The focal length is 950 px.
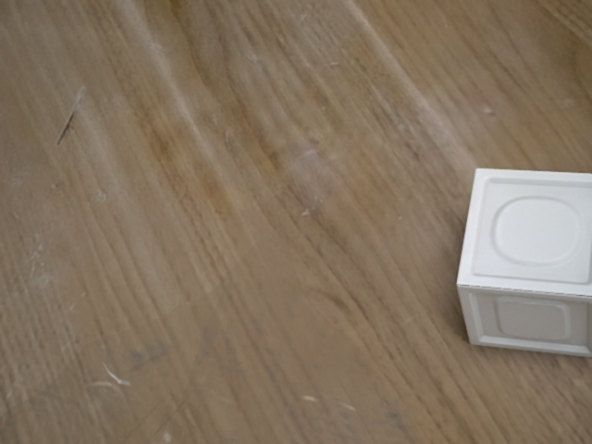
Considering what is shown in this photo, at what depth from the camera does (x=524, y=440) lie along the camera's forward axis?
14.47 inches

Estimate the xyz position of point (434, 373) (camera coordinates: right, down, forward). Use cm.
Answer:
(5.7, 6.3, 39.2)

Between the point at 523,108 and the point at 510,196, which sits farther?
the point at 523,108

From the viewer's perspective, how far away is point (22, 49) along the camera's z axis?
1.862 ft

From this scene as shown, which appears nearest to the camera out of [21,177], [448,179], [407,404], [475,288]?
[475,288]

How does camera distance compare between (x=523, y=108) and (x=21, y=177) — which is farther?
(x=21, y=177)

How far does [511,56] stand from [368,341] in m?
0.166

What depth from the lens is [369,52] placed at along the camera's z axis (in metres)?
0.496

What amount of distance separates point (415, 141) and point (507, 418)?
0.478 ft

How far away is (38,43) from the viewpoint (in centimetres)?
56.7

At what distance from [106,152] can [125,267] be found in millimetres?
76

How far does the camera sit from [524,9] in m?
0.485

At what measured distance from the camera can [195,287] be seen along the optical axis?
445 mm

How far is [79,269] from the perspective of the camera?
46.8 cm

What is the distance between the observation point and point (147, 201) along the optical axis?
480 millimetres

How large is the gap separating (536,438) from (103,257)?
0.224 meters

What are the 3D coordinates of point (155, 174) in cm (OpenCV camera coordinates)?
(-7.2, -2.5, 48.8)

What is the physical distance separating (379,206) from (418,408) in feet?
0.333

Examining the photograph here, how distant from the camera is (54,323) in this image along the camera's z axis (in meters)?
0.454

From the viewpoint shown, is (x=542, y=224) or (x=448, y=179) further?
(x=448, y=179)

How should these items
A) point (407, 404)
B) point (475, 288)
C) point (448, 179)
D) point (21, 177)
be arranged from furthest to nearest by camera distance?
point (21, 177)
point (448, 179)
point (407, 404)
point (475, 288)

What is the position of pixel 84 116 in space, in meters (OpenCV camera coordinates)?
(-0.117, -0.059, 0.524)

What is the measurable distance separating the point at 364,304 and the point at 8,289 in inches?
7.17
